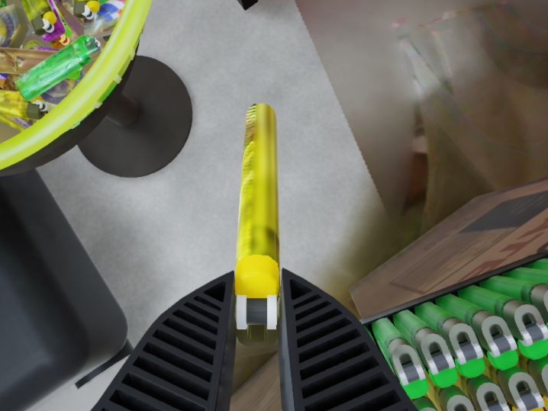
**Taking depth into account, what's the distance between the yellow-green plastic basket @ x=130, y=26 and the green lighter @ x=56, y=72? Use a full sentence.**
The straight-line distance between the yellow-green plastic basket @ x=130, y=26 and the green lighter @ x=56, y=72 is 9 cm.

**The yellow lighter @ x=256, y=319 — depth? Use a full sentence.**
Measured from the camera, the yellow lighter @ x=256, y=319 is 10 cm away.

**Determine whether the green lighter @ x=56, y=72 is positioned at a distance of less than 28 cm from the camera.**
no

